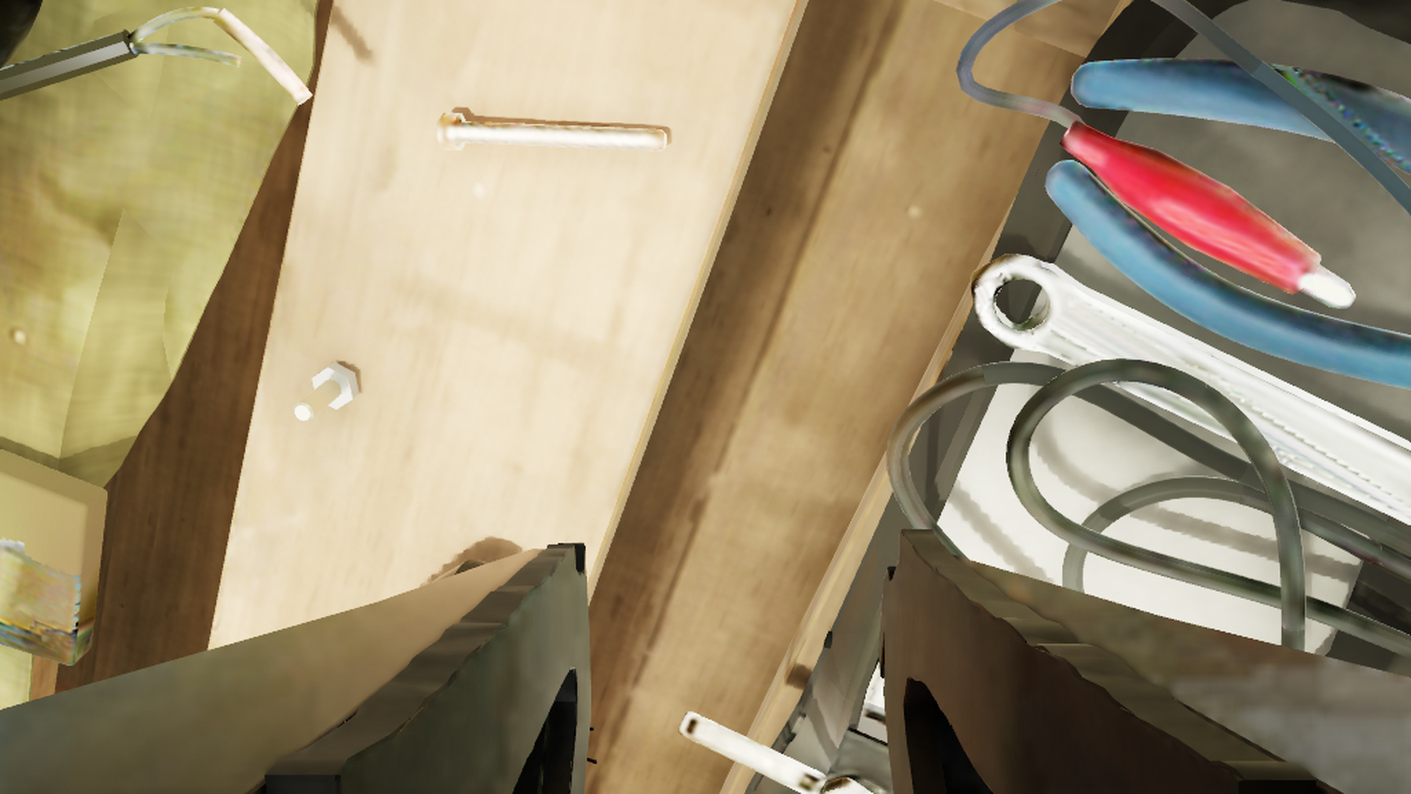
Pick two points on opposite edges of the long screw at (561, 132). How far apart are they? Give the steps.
Actual size ≈ 4.9 cm
Edge pixels: (437, 131), (665, 133)
Size in pixels = √((665 - 437)² + (133 - 131)²) = 228 px
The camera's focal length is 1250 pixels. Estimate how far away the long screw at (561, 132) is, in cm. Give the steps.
Distance from the camera = focal length × actual size / size in pixels = 1250 × 4.9 / 228 = 26.9 cm
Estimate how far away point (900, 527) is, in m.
0.28
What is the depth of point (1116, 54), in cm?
23.5
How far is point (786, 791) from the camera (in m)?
0.31
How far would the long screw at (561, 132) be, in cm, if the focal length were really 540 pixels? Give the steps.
Distance from the camera = focal length × actual size / size in pixels = 540 × 4.9 / 228 = 11.6 cm
